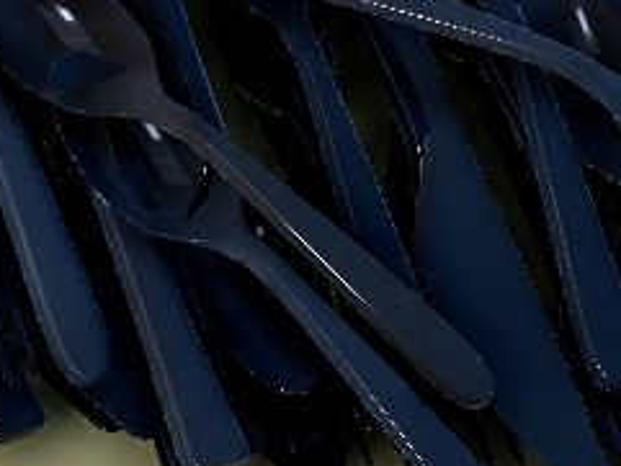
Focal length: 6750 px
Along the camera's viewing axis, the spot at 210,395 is one hundred thirty-one centimetres out.
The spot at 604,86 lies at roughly one hundred thirty-four centimetres from the camera.
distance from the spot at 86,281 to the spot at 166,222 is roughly two centimetres
